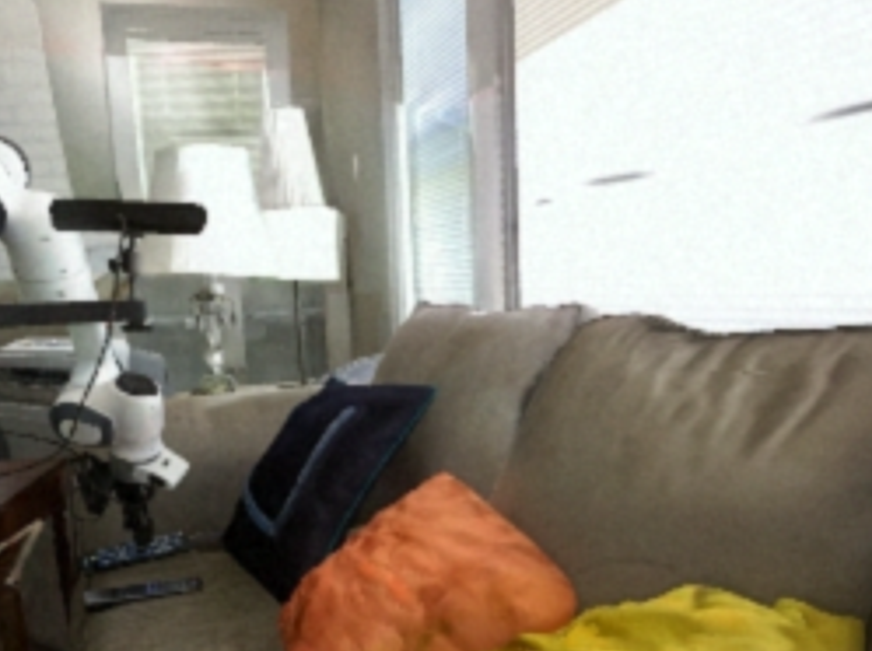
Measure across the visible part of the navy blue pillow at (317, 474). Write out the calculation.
Actual span ≈ 37.4 cm
Endpoints: (252, 573), (377, 385)
Apparent span = sqrt((377 - 252)^2 + (573 - 385)^2) = 226 px
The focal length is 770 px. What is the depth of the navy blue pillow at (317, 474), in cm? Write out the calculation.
Depth = focal length * actual span / apparent span = 770 * 37.4 / 226 = 127.4 cm
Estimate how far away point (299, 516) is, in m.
1.201
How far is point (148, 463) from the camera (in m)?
1.295
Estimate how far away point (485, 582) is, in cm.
85.7
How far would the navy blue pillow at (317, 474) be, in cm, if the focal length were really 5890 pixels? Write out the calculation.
Depth = focal length * actual span / apparent span = 5890 * 37.4 / 226 = 974.7 cm
